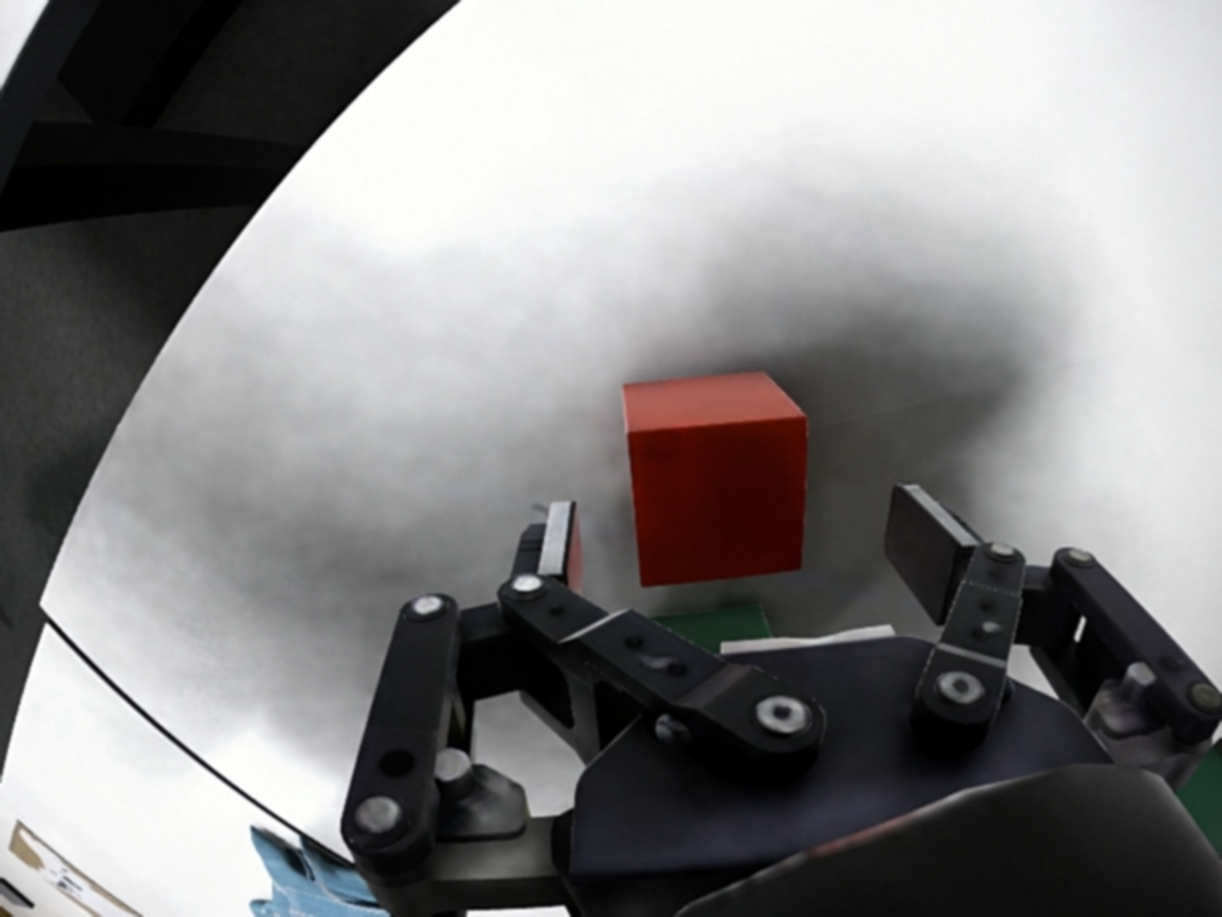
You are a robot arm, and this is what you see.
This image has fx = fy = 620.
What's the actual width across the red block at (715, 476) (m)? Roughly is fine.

0.05 m

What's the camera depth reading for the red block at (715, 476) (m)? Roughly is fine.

0.17 m

